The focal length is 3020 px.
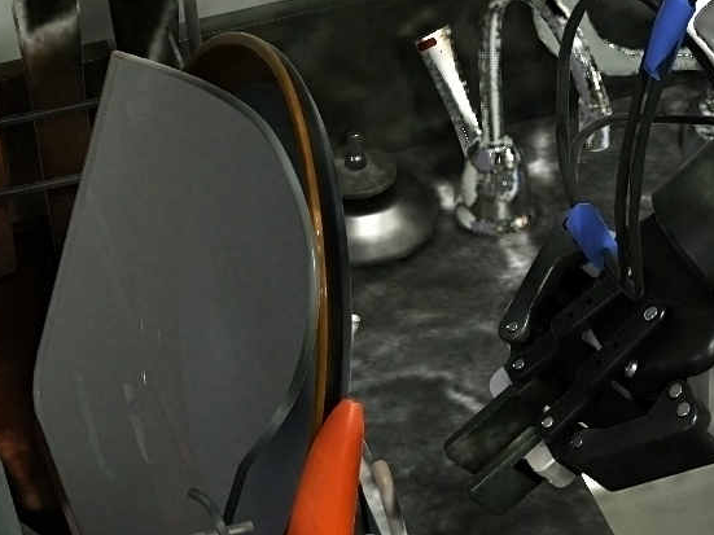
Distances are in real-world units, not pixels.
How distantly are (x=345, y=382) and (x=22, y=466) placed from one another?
11.37 inches

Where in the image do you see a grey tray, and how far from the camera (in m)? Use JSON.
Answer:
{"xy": [202, 205], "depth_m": 1.239}

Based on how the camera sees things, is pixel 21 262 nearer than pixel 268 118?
No

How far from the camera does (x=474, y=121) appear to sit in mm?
1530

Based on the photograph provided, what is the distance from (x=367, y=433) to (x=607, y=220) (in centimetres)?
19.5

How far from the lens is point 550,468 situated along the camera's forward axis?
1.144 meters

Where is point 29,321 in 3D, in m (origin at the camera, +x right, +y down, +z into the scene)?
(-0.162, 0.027, 1.492)

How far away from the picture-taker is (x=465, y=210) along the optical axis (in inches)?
60.42

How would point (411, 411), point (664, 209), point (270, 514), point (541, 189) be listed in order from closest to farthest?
point (664, 209) → point (270, 514) → point (411, 411) → point (541, 189)

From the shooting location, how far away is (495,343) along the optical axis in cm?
147.0

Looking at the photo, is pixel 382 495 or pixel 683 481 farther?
pixel 683 481

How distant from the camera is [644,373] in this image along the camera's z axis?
1.131 meters

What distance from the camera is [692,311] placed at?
1128 millimetres

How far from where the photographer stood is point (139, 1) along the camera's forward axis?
4.699ft

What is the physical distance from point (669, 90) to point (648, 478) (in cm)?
52.3

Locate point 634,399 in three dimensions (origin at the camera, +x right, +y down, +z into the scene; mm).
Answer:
(106, 51, 1154)

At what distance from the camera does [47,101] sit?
145.2cm

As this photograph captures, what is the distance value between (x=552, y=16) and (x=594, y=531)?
0.240 meters
